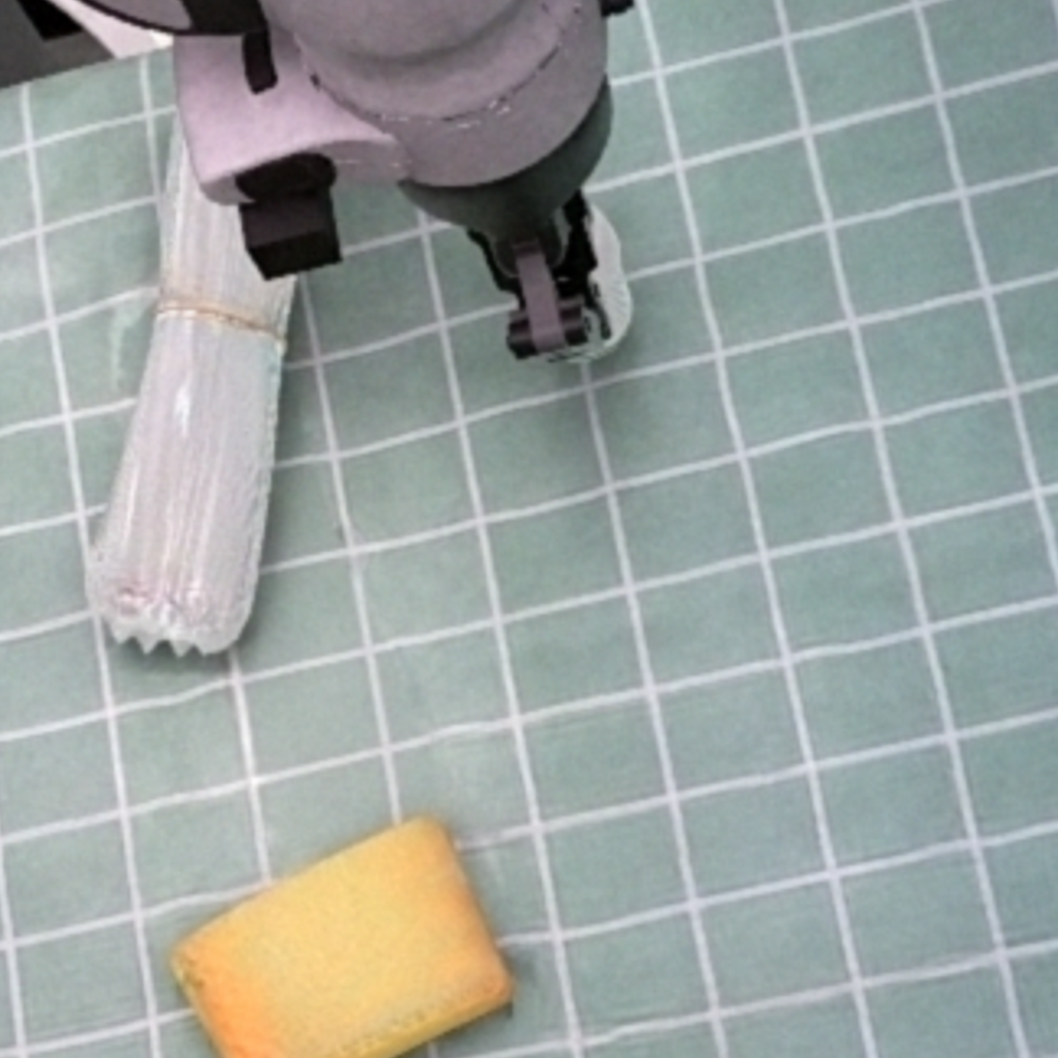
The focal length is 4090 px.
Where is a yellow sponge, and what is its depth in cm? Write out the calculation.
Pixel: (337, 984)
Opposite edges: (209, 1037), (476, 901)
Apparent size = √((476 - 209)² + (1037 - 901)²) = 300 px
Real size ≈ 10.0 cm
Distance = focal length · real size / apparent size = 4090 · 10.0 / 300 = 136.3 cm
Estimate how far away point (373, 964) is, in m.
1.34
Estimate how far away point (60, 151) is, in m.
1.53
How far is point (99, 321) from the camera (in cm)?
149.8
